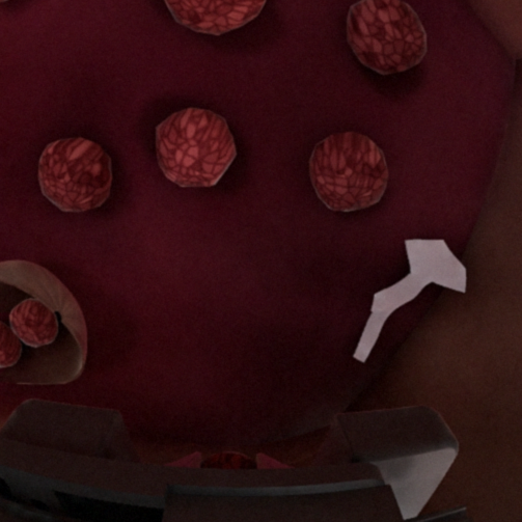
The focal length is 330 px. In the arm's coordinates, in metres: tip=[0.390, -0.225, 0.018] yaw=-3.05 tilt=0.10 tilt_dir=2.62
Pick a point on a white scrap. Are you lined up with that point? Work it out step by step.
White scrap: at (434, 264)
Where the gripper would land: (222, 398)
Gap right in the picture ≈ 0.093 m
Gap up in the picture ≈ 0.092 m
Picture right, in the arm's axes = (cos(yaw), sin(yaw)) = (cos(-3.05), sin(-3.05)) = (-0.996, -0.091)
Picture up, in the arm's axes = (-sin(yaw), cos(yaw)) = (0.091, -0.996)
Move = gap right × picture right + gap up × picture up = 0.093 × (-0.996, -0.091) + 0.092 × (0.091, -0.996) = (-0.084, -0.100) m
New position = tip + move = (0.390, -0.225) + (-0.084, -0.100) = (0.306, -0.325) m
Length of the move = √((-0.084)² + (-0.100)²) = 0.131 m
Lined up (within 0.02 m)? 0.131 ≥ 0.02, so no
